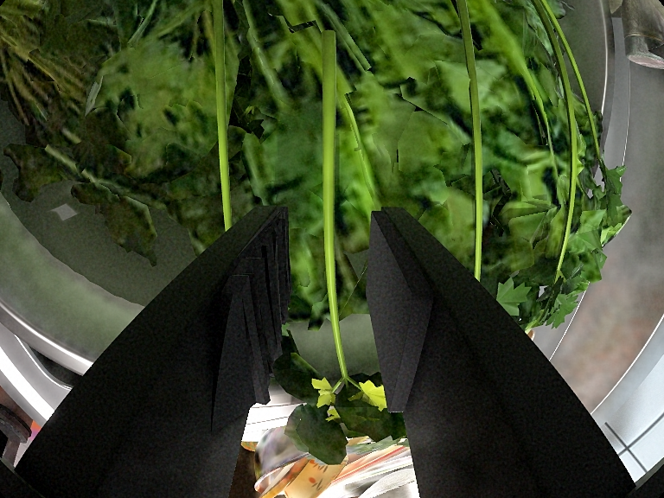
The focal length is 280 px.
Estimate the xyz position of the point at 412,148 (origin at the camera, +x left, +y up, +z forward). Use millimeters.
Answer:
(-28, 34, 90)

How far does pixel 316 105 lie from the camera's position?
0.085 metres

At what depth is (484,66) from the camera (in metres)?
0.076

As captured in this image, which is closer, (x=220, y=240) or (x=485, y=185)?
(x=220, y=240)

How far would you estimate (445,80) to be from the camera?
0.075 meters

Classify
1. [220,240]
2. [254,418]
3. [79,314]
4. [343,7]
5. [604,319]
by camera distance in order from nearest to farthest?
[220,240], [343,7], [79,314], [254,418], [604,319]

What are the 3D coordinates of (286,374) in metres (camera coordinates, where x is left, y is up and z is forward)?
(0.020, -0.054, 0.113)

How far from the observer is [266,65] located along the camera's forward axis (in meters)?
0.095

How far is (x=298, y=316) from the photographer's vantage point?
11.1 cm

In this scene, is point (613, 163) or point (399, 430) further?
point (613, 163)

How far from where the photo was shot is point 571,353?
253mm

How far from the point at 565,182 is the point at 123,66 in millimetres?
190

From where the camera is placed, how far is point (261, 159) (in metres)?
0.093

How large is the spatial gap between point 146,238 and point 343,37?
4.29 inches

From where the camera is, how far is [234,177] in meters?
0.113

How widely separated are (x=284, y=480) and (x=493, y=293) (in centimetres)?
31.7

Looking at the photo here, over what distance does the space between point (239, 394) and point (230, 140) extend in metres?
0.094
